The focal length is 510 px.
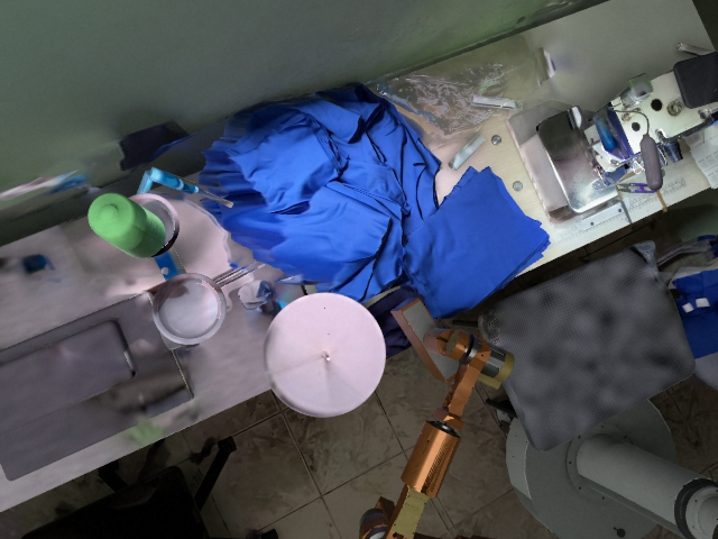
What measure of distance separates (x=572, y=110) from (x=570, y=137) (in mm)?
62

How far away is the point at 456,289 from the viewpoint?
118.2 cm

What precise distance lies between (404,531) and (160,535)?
2.975ft

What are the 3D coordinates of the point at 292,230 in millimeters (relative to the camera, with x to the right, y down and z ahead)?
(-142, -82, 1094)

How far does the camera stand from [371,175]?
114.3cm

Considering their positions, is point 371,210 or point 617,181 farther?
point 617,181

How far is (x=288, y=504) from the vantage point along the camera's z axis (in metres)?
1.861

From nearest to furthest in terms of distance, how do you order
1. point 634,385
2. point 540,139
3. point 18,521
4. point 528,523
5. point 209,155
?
point 209,155
point 540,139
point 634,385
point 18,521
point 528,523

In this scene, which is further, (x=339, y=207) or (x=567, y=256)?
(x=567, y=256)

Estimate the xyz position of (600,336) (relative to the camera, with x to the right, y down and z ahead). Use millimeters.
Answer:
(676, 187, 1439)

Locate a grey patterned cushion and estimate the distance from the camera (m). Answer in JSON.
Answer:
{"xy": [606, 349], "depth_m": 1.438}

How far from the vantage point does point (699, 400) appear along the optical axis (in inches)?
83.11

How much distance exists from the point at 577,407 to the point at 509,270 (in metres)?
0.504

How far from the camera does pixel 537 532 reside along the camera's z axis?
1978mm

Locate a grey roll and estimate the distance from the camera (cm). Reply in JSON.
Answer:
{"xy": [457, 164], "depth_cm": 119.4}

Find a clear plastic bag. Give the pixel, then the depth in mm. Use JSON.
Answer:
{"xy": [447, 113], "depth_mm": 1216}

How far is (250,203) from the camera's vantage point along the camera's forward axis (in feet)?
3.620

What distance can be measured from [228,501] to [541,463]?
1087 millimetres

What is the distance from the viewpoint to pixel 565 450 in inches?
65.84

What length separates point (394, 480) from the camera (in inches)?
75.56
